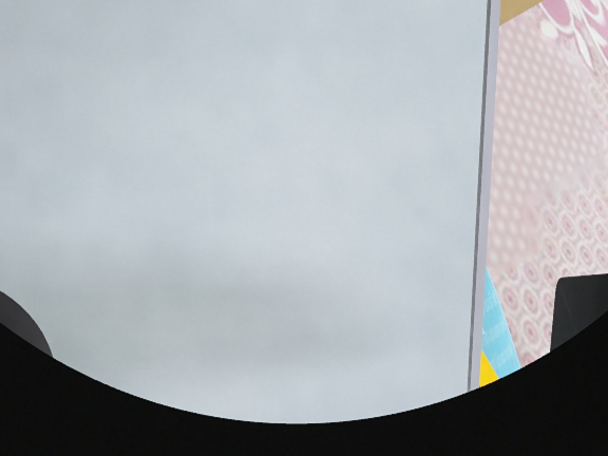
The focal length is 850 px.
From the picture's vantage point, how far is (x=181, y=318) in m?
0.141

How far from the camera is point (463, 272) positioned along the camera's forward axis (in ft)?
0.442

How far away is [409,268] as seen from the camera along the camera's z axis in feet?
0.445

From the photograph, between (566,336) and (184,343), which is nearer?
(566,336)

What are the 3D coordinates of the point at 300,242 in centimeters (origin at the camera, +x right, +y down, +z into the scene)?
(-0.1, 0.2, 13.7)

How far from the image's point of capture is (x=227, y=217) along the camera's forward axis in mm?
137

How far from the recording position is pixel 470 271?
135 mm

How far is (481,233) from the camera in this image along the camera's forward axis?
0.439 ft

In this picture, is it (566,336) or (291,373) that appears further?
(291,373)

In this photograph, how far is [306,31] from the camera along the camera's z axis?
0.131 m

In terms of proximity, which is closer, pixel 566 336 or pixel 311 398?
pixel 566 336

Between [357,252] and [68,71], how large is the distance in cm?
5.5

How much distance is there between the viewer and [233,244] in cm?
13.8

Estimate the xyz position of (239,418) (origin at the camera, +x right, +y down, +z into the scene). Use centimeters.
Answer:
(-1.1, 3.2, 14.3)

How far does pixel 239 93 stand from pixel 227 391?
0.162ft

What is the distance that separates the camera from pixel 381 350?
0.138m

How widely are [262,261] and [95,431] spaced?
12.0 cm

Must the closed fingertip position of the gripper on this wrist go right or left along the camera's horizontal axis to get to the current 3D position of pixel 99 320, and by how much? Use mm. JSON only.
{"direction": "left", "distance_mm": 21}

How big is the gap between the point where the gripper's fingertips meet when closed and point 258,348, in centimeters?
1.6

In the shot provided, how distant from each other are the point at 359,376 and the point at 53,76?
2.73 inches

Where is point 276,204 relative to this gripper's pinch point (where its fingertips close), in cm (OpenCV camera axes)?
(0.9, -1.8, 1.0)

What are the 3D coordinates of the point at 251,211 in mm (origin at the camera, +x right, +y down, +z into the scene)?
(-8, -3, 137)
